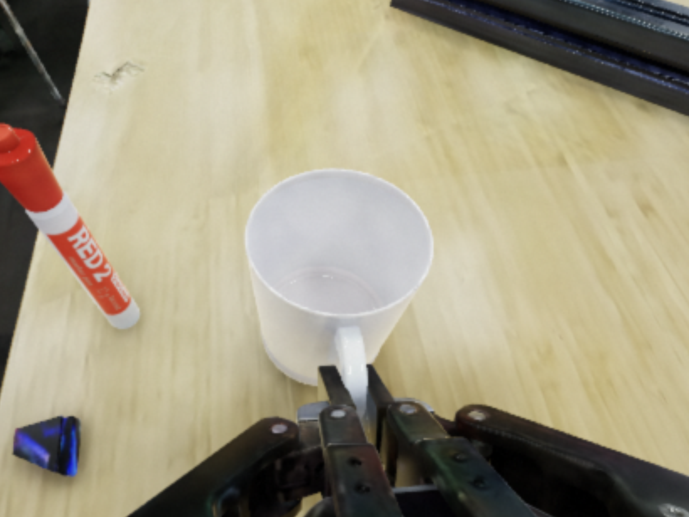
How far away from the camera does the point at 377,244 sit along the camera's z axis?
211 mm

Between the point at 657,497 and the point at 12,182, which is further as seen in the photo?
the point at 12,182

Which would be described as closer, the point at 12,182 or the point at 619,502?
the point at 619,502

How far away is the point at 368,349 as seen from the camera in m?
0.18

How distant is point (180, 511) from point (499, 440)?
82 mm

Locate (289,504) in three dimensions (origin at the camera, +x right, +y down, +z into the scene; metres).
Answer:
(-0.017, 0.071, 0.107)

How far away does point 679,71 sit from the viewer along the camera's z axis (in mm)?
388

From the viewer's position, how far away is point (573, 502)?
0.11 metres

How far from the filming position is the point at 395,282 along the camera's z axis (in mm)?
208

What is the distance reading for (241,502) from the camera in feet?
0.29

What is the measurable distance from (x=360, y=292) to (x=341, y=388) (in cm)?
9.9

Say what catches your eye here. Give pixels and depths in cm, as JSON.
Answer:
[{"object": "white cup", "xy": [308, 229], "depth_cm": 21.1}, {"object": "black blue wedge", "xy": [61, 435], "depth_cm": 16.5}]

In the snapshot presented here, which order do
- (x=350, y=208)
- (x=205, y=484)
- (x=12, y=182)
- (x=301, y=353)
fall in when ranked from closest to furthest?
(x=205, y=484) → (x=12, y=182) → (x=301, y=353) → (x=350, y=208)

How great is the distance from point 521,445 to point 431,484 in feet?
0.10

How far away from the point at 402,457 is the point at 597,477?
43 mm

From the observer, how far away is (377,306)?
229 millimetres

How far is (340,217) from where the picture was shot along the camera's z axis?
8.22 inches

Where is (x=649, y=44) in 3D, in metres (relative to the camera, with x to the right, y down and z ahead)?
(0.212, -0.145, 0.378)
